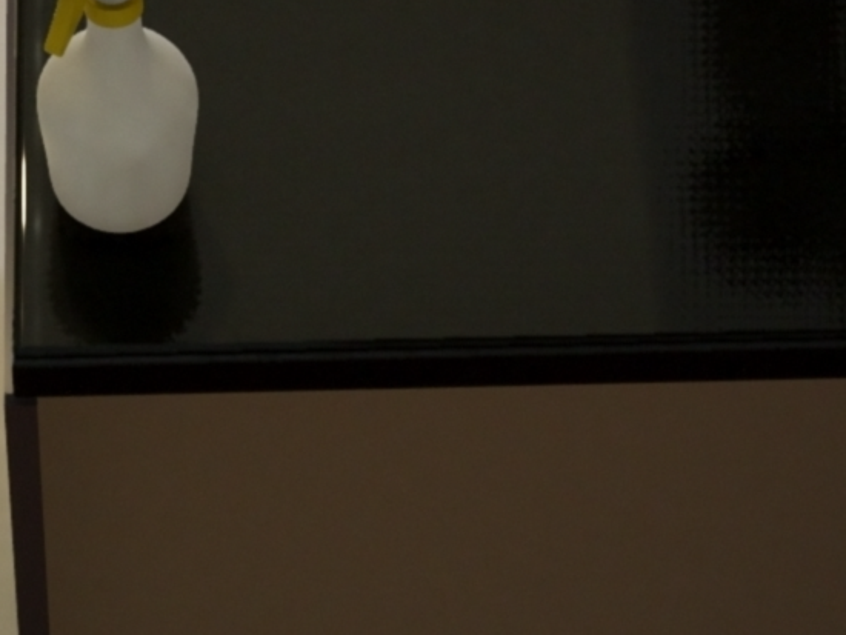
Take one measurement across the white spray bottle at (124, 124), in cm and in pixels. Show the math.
Physical span ~ 8.3 cm
Edge pixels: (40, 124), (194, 124)
Span in pixels = 194 - 40 = 154 px
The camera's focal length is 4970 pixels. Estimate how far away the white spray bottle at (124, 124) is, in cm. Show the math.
Distance from the camera = focal length * physical span / span in pixels = 4970 * 8.3 / 154 = 267.9 cm
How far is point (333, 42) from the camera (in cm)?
282.5
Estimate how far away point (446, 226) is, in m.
2.731
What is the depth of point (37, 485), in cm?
274.4
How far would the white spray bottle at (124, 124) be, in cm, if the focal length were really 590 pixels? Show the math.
Distance from the camera = focal length * physical span / span in pixels = 590 * 8.3 / 154 = 31.8 cm
